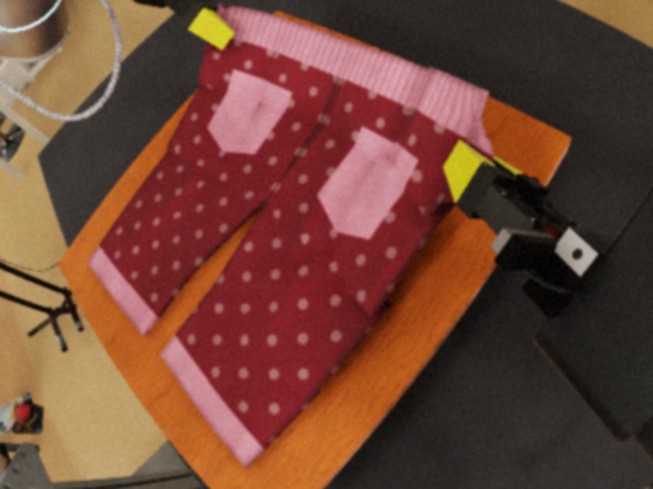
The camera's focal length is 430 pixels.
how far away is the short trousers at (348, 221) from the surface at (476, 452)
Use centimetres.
21.7
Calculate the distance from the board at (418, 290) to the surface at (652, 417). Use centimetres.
18.9
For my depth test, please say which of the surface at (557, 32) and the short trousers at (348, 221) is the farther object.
surface at (557, 32)
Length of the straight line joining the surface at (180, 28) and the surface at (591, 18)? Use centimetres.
63.4
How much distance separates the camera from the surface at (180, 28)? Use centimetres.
63.6
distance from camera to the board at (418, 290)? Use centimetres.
29.3
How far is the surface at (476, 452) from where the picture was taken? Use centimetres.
30.8
